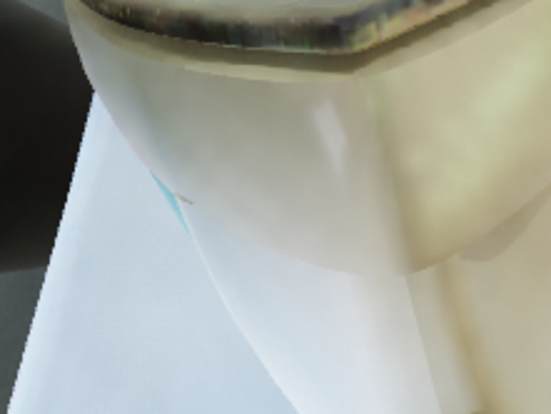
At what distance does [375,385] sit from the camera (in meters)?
0.15

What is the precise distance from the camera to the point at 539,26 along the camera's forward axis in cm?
13.4

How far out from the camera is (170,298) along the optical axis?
0.37m

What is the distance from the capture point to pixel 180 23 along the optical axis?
0.462 ft

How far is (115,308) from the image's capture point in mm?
371

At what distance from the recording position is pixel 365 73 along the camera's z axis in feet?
0.39

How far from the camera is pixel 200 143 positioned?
0.14 m

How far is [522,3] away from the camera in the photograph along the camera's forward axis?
0.435 ft

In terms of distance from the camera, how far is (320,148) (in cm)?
12.3
